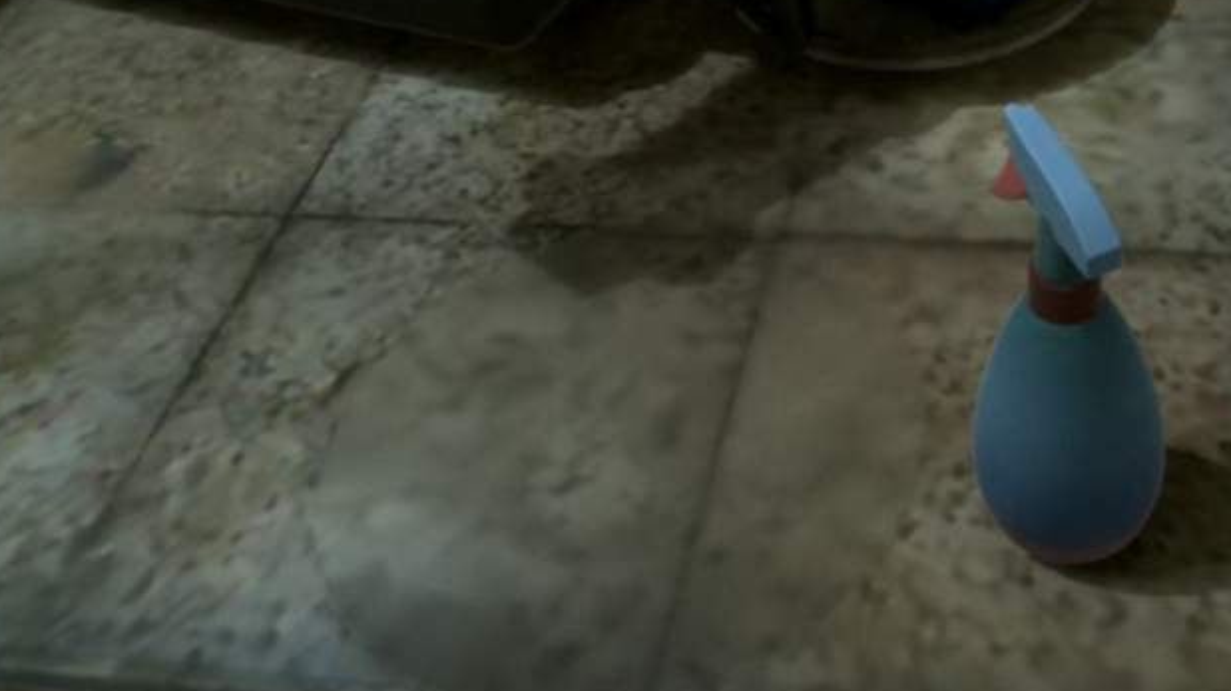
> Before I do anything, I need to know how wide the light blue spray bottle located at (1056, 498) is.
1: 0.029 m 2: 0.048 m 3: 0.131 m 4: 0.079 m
4
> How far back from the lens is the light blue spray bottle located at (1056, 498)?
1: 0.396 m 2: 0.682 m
2
